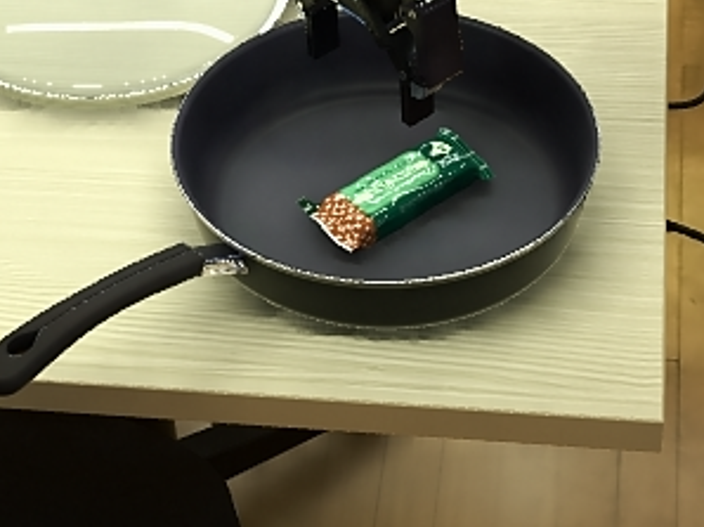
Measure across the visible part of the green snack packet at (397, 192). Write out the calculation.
Real size ≈ 4.3 cm
Opposite edges: (384, 165), (412, 222)
Size in pixels = sqrt((412 - 384)^2 + (222 - 165)^2) = 64 px
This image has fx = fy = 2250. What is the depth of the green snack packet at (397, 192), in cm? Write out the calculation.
Distance from the camera = focal length * real size / size in pixels = 2250 * 4.3 / 64 = 151.2 cm
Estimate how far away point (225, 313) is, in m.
1.434
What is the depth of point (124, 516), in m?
1.634
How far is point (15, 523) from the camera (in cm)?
164.5
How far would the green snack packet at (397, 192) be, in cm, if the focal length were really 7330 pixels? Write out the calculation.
Distance from the camera = focal length * real size / size in pixels = 7330 * 4.3 / 64 = 492.5 cm
